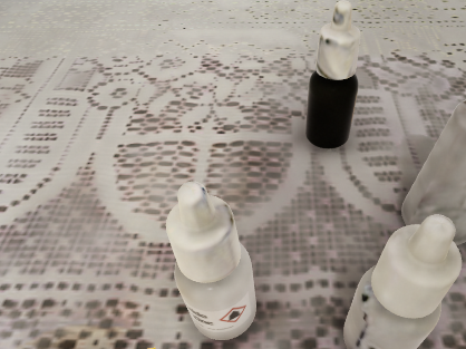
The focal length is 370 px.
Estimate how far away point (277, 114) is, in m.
0.212
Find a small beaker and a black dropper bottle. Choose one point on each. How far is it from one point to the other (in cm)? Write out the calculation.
Small beaker: at (463, 190), depth ≈ 13.1 cm
Black dropper bottle: at (329, 128), depth ≈ 18.0 cm
Gap across the image ≈ 5.2 cm
Depth gap = 18.0 - 13.1 = 4.9 cm
Straight-line distance = √(gap across the image² + depth gap²) = √(5.2² + 4.9²) = 7.1 cm
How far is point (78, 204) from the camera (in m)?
0.171
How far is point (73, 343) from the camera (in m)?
0.131
